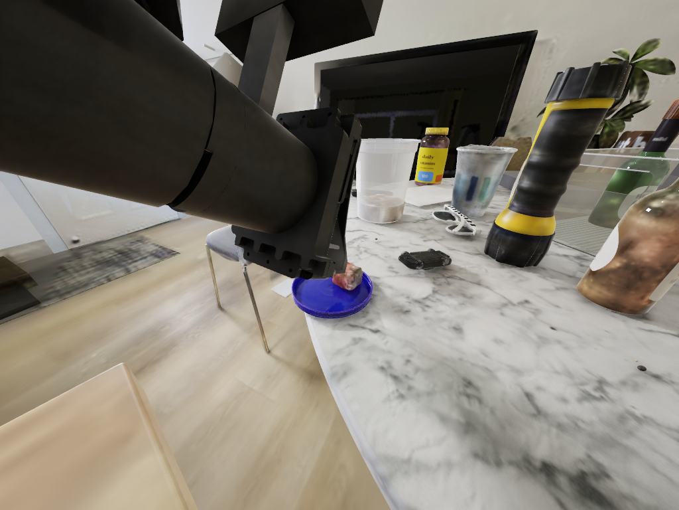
How far is the red capped bottle at pixel (x=632, y=266) from where the picture was taken, in metres? 0.189
How far is point (x=595, y=339) from where the picture was taken, in metres? 0.180
How far is point (x=178, y=477) from where the picture was taken, in metres? 0.075
How far is the chair at pixel (x=223, y=247) from where the picture was taken, in metres? 0.941
How far is the yellow capped jar at pixel (x=428, y=167) from where the picture was taken, in metres? 0.640
How far is the cup at pixel (x=486, y=176) from where the picture was taken, in metres? 0.388
Let me know the depth of the translucent plastic tub at pixel (x=387, y=170). (Unit: metres) 0.353
Find the depth of point (x=171, y=402). (Unit: metres) 0.813
